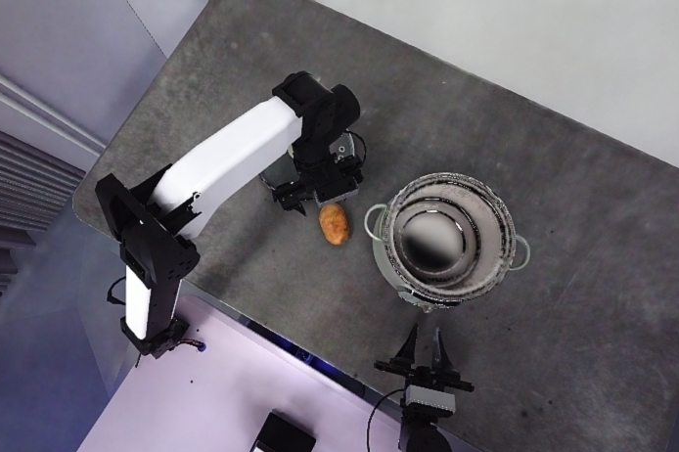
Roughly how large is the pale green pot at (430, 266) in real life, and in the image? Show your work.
Physical span ≈ 25.9 cm
Opposite edges: (384, 277), (503, 203)
Apparent span = sqrt((503 - 384)^2 + (277 - 203)^2) = 140 px
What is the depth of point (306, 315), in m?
0.661
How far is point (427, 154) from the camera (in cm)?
72.1
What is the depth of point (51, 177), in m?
1.371
